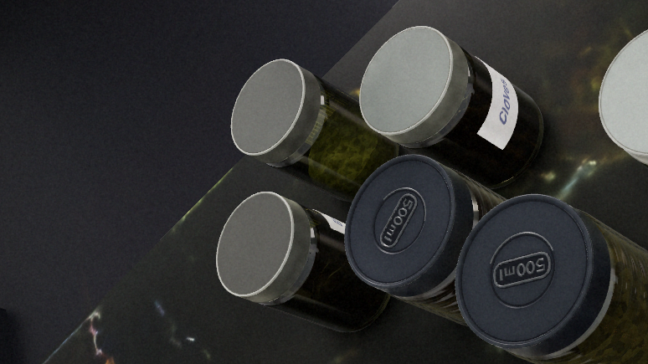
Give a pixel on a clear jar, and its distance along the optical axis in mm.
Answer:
[622, 346], 556 mm

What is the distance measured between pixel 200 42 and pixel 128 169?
36.0 centimetres

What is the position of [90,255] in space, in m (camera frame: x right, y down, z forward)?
(-0.571, 0.180, 2.470)

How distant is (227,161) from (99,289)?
0.48 meters

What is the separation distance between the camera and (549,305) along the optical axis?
0.53 m

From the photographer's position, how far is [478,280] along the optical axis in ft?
1.86

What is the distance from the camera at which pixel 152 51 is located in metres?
2.59

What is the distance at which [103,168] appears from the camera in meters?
2.56

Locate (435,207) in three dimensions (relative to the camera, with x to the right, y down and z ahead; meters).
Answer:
(0.068, 0.016, 0.608)

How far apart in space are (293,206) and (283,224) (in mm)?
17

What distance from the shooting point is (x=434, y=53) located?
0.64 m

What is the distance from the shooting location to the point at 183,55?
8.126 feet

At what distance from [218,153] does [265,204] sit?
5.104ft

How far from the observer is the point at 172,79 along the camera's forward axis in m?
2.48

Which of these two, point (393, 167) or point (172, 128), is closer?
point (393, 167)

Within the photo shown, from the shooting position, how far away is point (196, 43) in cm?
245.5

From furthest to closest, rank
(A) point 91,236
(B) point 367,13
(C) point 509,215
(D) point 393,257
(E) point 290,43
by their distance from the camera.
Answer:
1. (A) point 91,236
2. (E) point 290,43
3. (B) point 367,13
4. (D) point 393,257
5. (C) point 509,215

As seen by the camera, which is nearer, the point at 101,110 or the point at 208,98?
the point at 208,98
